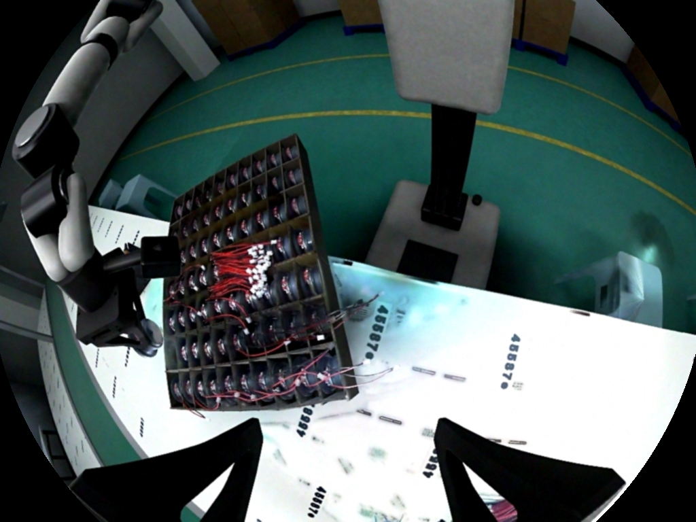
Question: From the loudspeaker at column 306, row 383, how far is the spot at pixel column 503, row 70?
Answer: about 47.3 centimeters

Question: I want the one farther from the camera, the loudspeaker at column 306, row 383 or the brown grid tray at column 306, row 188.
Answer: the brown grid tray

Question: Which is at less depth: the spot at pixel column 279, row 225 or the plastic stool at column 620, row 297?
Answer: the spot at pixel column 279, row 225

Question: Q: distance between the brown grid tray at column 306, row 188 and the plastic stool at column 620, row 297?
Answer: about 90.3 centimeters

